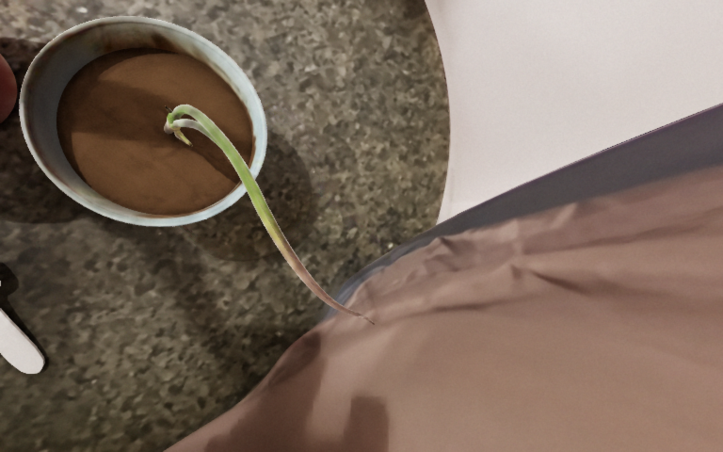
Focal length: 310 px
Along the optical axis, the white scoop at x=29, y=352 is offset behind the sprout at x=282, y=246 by 16 cm.
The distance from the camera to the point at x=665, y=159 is 18 cm.
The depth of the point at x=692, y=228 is 14 cm.
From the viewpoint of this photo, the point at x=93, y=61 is 22 cm away.
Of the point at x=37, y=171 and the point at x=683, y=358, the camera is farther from the point at x=37, y=171.
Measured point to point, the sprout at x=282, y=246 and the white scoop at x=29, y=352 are 32 cm apart.
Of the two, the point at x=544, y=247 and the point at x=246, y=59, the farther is the point at x=246, y=59.
